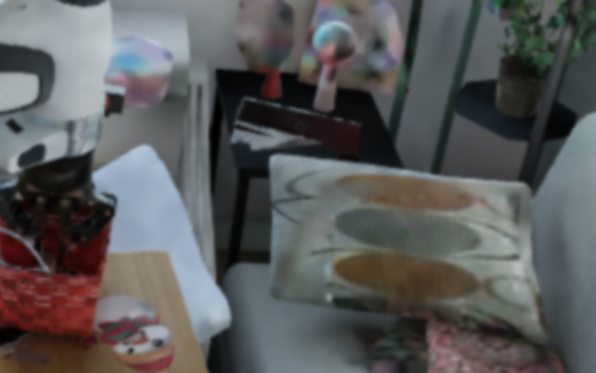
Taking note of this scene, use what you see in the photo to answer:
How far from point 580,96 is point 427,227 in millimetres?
730

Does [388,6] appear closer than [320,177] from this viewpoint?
No

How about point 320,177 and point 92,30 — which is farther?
point 320,177

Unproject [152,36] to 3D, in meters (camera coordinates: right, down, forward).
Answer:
(-0.301, -0.313, 2.415)

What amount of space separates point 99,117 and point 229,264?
1.34 metres

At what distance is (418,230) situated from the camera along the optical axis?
6.950ft

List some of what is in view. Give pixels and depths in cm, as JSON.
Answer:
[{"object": "flat rectangular box", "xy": [317, 131], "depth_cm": 234.6}, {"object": "cushion", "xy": [420, 251], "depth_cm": 211.0}]

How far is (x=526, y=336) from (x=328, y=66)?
28.94 inches

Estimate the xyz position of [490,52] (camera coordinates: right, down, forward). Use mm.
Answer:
(440, -310, 2753)

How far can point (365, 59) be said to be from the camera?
2632 mm

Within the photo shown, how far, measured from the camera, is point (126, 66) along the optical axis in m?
2.06

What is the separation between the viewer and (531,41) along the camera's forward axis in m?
2.36

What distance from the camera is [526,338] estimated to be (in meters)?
2.12

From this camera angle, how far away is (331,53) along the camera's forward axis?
2.47 metres

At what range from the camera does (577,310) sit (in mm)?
2090

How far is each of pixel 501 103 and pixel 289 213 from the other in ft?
1.96

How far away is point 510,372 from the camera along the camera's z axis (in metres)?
2.05

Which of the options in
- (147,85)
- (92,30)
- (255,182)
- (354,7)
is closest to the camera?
(92,30)
